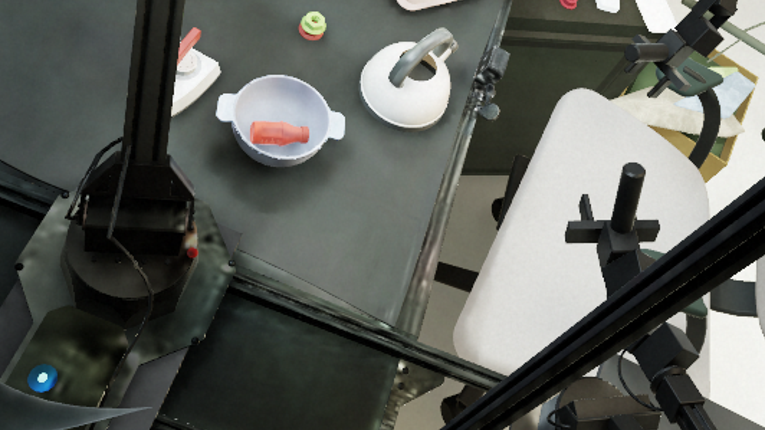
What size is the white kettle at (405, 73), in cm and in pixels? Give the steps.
Actual size ~ 11.9 cm
Opposite edges: (397, 130), (411, 41)
Size in the image = sqrt((411 - 397)**2 + (130 - 41)**2) = 90 px
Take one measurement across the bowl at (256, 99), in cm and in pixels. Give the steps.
Actual size ~ 12.1 cm
Opposite edges: (241, 148), (315, 89)
Size in the image = sqrt((315 - 241)**2 + (148 - 89)**2) = 95 px
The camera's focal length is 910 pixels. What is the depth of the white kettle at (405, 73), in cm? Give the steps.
Depth = focal length * actual size / size in the image = 910 * 11.9 / 90 = 120.3 cm
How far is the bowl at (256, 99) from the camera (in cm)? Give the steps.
Depth = focal length * actual size / size in the image = 910 * 12.1 / 95 = 115.9 cm
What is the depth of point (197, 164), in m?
1.08
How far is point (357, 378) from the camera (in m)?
1.01
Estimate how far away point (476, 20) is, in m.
1.36
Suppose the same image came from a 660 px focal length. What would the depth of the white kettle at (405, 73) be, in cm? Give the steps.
Depth = focal length * actual size / size in the image = 660 * 11.9 / 90 = 87.3 cm
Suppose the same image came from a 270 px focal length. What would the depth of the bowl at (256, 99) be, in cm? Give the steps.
Depth = focal length * actual size / size in the image = 270 * 12.1 / 95 = 34.4 cm
